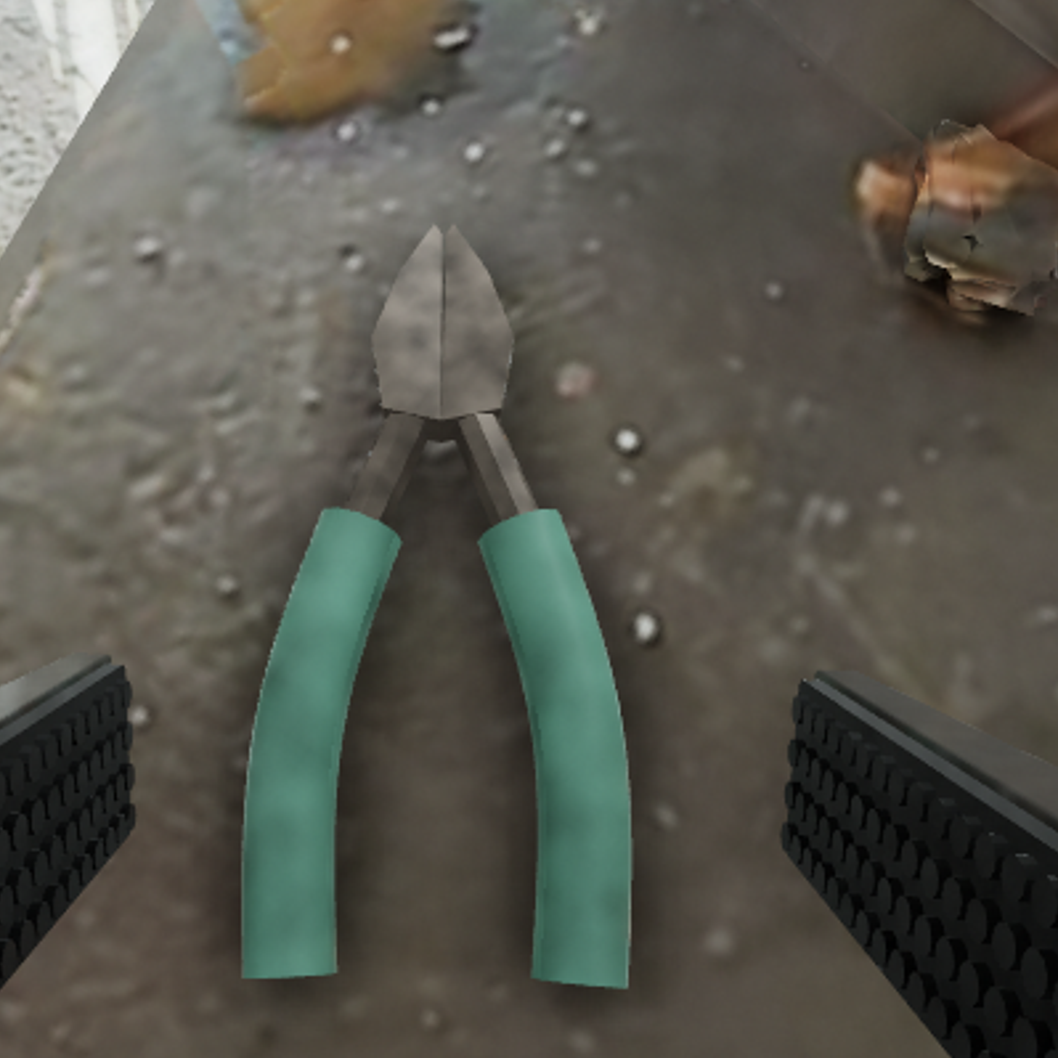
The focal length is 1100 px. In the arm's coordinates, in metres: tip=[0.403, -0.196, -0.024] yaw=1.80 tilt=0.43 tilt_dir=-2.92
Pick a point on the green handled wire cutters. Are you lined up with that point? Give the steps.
Green handled wire cutters: at (542, 552)
Where the gripper would land: (451, 778)
Error right in the image: about 0.011 m
Error up in the image: about 0.031 m
Image right, in the arm's axes = (cos(yaw), sin(yaw)) = (cos(1.80), sin(1.80)) = (-0.227, 0.974)
Image up, in the arm's axes = (-sin(yaw), cos(yaw)) = (-0.974, -0.227)
Move = error right * image right + error up * image up = 0.011 * (-0.227, 0.974) + 0.031 * (-0.974, -0.227) = (-0.033, 0.004) m
New position = tip + move = (0.403, -0.196) + (-0.033, 0.004) = (0.370, -0.192) m
Distance to move = sqrt((-0.033)^2 + 0.004^2) = 0.033 m
Lined up (within 0.02 m)? 0.033 >= 0.02, so no
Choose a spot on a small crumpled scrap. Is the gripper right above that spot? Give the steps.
Small crumpled scrap: at (974, 208)
Where the gripper would land: (451, 778)
Error right in the image: about 0.080 m
Error up in the image: about 0.091 m
Image right, in the arm's axes = (cos(yaw), sin(yaw)) = (cos(1.80), sin(1.80)) = (-0.227, 0.974)
Image up, in the arm's axes = (-sin(yaw), cos(yaw)) = (-0.974, -0.227)
Move = error right * image right + error up * image up = 0.080 * (-0.227, 0.974) + 0.091 * (-0.974, -0.227) = (-0.107, 0.057) m
New position = tip + move = (0.403, -0.196) + (-0.107, 0.057) = (0.296, -0.139) m
Distance to move = sqrt((-0.107)^2 + 0.057^2) = 0.121 m
Lined up (within 0.02 m)? 0.121 >= 0.02, so no
